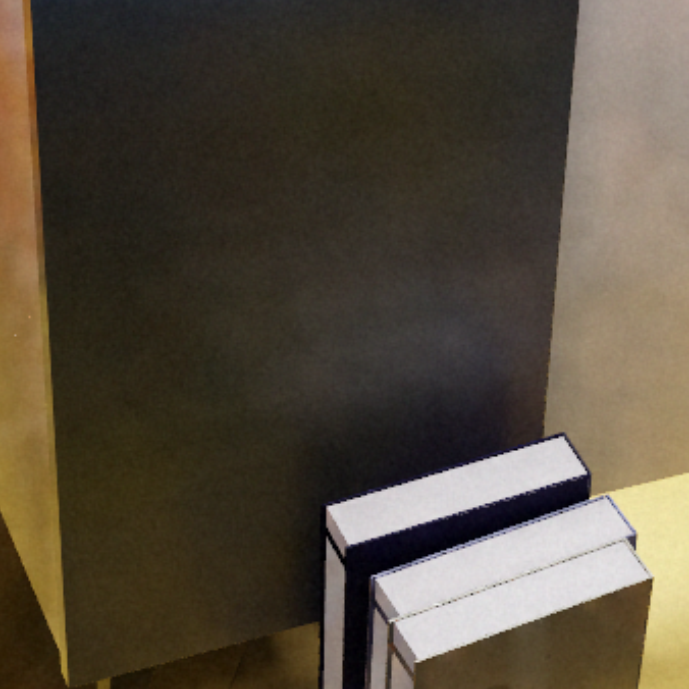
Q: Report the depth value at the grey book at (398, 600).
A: Roughly 2.01m.
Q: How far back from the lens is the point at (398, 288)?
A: Roughly 2.00m.
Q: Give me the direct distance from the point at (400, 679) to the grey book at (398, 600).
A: Roughly 0.05m.
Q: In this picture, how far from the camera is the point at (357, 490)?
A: Roughly 2.11m.
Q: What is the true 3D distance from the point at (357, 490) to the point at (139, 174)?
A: Roughly 0.32m.
